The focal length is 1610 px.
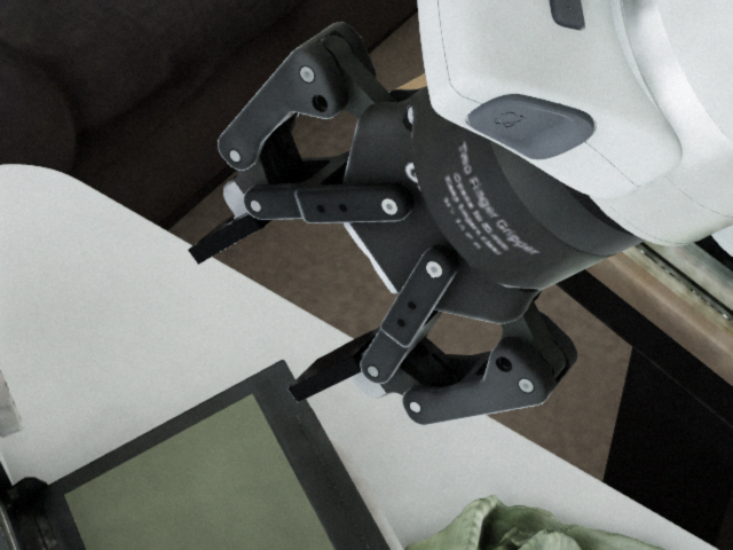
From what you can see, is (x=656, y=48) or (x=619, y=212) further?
(x=619, y=212)

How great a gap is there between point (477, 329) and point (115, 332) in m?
1.05

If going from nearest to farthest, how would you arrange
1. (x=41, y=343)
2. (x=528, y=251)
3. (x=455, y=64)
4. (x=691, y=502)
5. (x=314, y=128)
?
(x=455, y=64), (x=528, y=251), (x=41, y=343), (x=691, y=502), (x=314, y=128)

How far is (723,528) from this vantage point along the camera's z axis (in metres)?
1.19

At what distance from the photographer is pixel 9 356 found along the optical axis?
102.5cm

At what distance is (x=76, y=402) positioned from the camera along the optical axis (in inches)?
39.38

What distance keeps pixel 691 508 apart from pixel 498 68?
86.0 cm

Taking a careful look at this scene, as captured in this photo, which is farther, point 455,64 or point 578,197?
point 578,197

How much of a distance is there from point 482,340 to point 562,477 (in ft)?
3.48

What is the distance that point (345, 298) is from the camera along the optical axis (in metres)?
2.07

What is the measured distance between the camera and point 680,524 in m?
1.22

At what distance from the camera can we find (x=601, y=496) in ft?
3.15

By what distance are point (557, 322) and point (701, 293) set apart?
3.278ft

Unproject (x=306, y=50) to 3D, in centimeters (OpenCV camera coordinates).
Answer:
(-1.9, -7.0, 50.6)

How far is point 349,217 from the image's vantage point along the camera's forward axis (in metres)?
0.52

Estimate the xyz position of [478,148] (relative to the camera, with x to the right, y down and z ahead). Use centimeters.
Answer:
(3.2, -3.7, 46.5)

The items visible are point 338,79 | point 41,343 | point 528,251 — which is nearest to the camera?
point 528,251

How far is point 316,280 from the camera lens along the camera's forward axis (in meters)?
2.10

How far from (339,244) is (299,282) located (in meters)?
0.09

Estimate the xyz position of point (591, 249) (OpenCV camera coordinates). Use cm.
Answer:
(6.6, -0.8, 47.0)

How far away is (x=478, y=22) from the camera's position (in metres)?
0.40

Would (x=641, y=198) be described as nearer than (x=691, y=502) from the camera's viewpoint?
Yes

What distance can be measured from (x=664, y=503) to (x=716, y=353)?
0.707 feet
